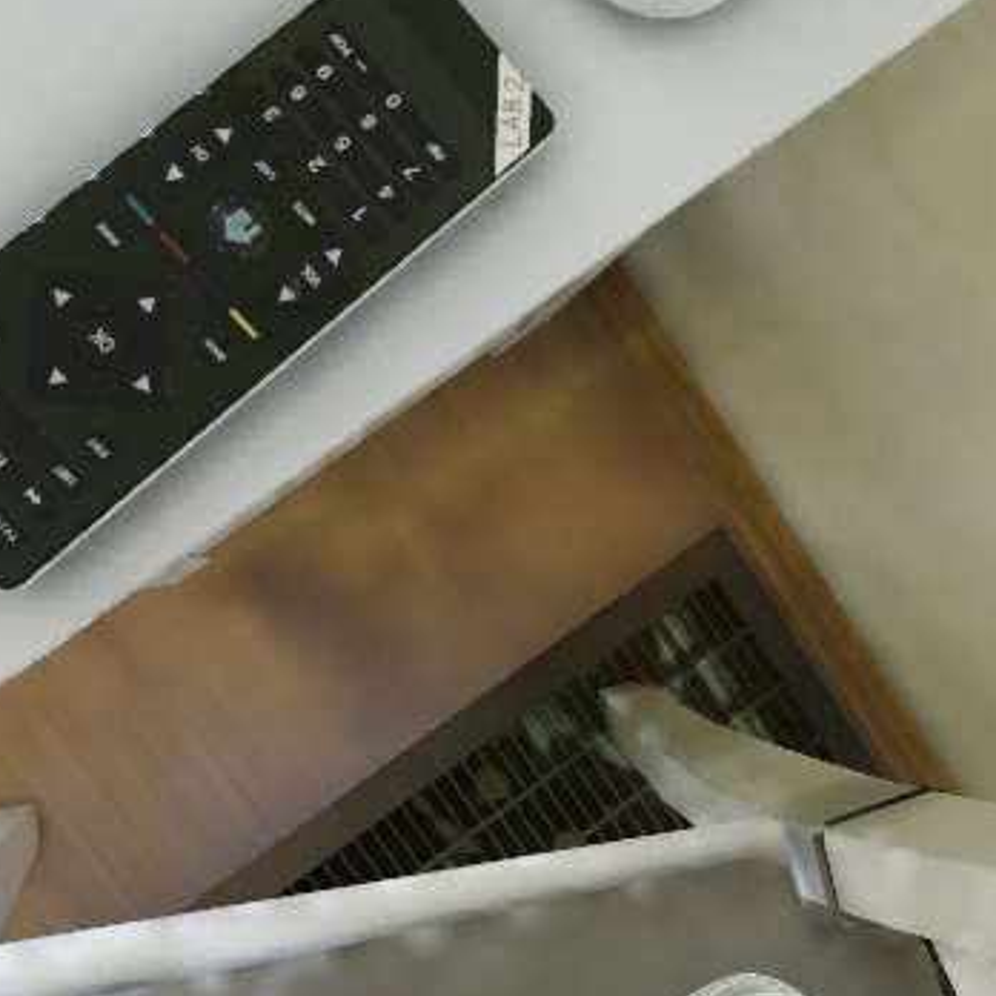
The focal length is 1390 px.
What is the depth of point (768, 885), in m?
0.513
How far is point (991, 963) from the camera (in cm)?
46.6
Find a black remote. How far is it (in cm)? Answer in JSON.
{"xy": [138, 379], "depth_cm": 29.4}
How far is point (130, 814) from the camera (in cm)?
91.4
